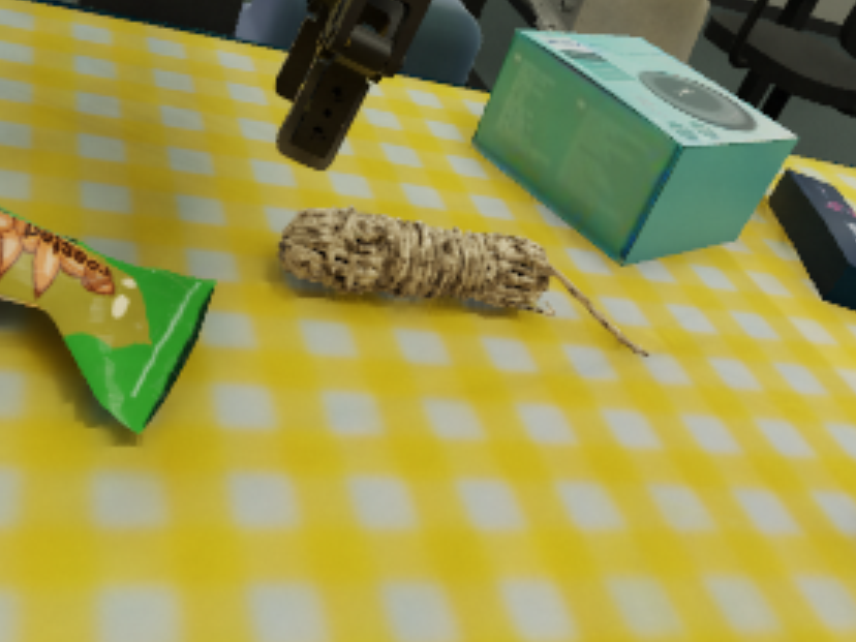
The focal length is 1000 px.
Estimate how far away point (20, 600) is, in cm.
33.6
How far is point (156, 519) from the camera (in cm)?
38.2
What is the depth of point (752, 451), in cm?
55.2
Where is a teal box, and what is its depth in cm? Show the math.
Position in the image: (556, 131)
Opposite edges: (499, 69), (745, 223)
Size in the image = √((745 - 499)² + (223 - 69)²) = 290 px
Actual size ≈ 22.5 cm
Depth = focal length × actual size / size in the image = 1000 × 22.5 / 290 = 77.6 cm
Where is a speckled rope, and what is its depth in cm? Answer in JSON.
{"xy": [389, 265], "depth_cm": 53.5}
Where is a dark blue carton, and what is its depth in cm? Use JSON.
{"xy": [832, 221], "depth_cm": 78.7}
